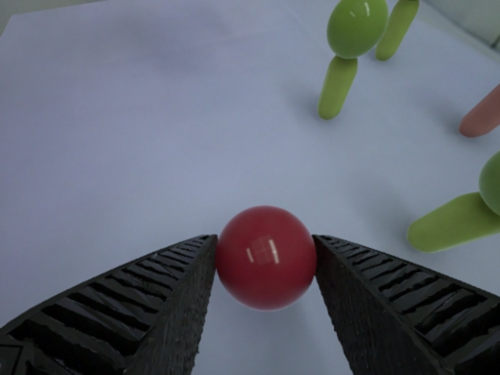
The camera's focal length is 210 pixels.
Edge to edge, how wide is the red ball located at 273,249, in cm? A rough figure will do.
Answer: 3 cm
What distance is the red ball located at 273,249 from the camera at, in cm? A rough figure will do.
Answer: 6 cm
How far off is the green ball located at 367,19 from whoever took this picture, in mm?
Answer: 118 mm
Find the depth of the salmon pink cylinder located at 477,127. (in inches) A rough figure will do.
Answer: 6 in
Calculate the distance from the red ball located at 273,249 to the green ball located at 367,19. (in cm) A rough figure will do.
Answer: 14 cm
